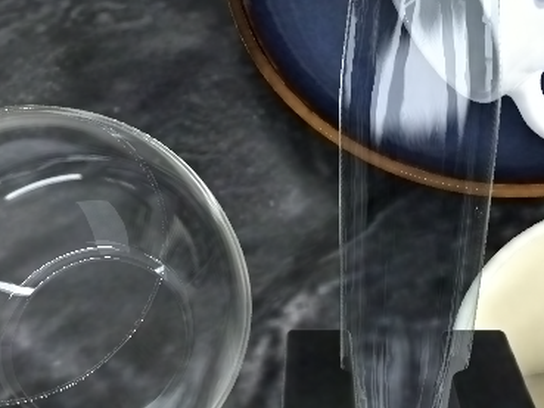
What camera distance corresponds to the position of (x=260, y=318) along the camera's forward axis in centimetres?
36.4

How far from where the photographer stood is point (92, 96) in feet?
1.338

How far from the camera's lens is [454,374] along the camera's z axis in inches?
3.82

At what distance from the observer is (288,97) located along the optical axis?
1.197 feet

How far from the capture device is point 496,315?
0.295 meters

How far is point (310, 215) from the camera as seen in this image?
0.378 metres

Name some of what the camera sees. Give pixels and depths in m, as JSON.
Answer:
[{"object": "clear fork", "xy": [413, 174], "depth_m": 0.080}, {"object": "clear glass bowl", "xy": [43, 377], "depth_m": 0.359}]

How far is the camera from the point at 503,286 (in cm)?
27.2

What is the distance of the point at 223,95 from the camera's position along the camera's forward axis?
40.3 centimetres
